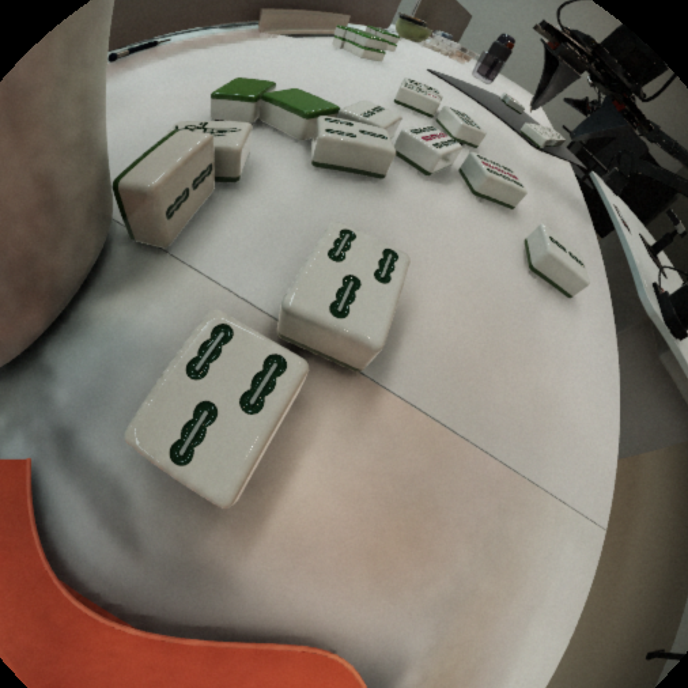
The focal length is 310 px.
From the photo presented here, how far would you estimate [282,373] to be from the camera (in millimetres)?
77

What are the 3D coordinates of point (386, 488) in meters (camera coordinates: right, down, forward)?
(0.014, 0.048, 0.093)

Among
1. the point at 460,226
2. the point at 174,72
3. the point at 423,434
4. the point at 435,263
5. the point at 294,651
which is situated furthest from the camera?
the point at 174,72

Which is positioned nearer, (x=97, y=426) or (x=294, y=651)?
(x=294, y=651)

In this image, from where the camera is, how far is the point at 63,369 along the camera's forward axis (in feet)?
0.26

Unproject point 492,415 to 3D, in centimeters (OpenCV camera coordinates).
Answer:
(6.3, 2.9, 11.7)

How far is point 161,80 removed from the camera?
0.19 metres

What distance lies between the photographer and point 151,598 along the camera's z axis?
0.187 ft

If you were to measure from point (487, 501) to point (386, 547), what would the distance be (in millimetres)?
45

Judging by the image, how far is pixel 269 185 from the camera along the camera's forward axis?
141 millimetres

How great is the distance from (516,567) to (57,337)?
0.21m

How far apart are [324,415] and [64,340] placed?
0.340 feet

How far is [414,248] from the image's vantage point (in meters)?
0.15

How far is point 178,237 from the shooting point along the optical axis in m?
0.11

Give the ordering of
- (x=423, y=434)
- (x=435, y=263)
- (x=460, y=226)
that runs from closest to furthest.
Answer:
(x=423, y=434) → (x=435, y=263) → (x=460, y=226)

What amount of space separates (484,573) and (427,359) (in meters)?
0.09

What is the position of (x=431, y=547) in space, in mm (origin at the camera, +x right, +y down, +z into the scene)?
(31, 70, 87)

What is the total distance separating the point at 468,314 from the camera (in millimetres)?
137

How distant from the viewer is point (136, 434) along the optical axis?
0.06 metres

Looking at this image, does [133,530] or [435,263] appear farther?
[435,263]

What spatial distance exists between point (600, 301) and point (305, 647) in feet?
0.99

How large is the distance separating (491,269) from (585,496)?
138mm
